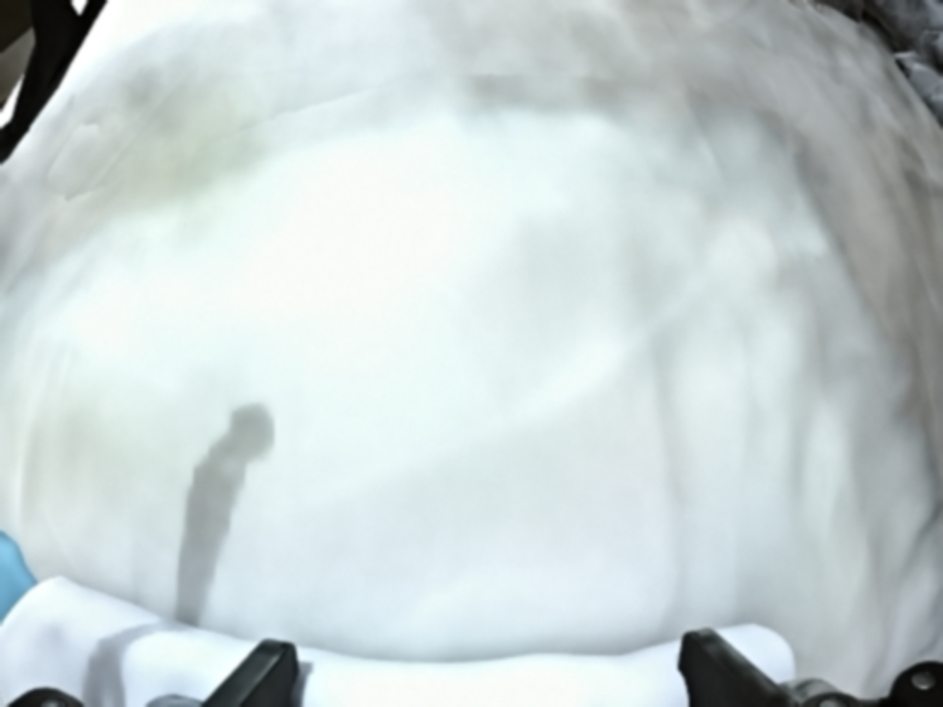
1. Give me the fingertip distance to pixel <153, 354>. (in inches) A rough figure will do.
5 in
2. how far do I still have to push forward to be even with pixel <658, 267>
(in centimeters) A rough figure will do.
3 cm
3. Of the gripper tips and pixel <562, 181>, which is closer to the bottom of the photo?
the gripper tips
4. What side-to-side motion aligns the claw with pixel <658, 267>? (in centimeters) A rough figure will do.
right 6 cm
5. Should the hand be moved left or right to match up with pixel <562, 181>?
right
